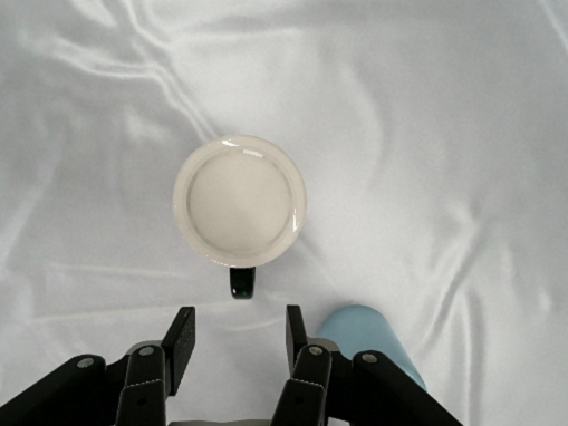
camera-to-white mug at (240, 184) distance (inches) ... 7.4
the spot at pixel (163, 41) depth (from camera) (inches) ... 10.0
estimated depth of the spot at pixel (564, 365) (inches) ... 12.6
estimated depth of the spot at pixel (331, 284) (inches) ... 11.5
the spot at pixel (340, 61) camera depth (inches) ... 10.6
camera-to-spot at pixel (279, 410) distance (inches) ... 3.1
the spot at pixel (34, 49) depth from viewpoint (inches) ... 9.7
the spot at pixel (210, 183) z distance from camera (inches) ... 7.4
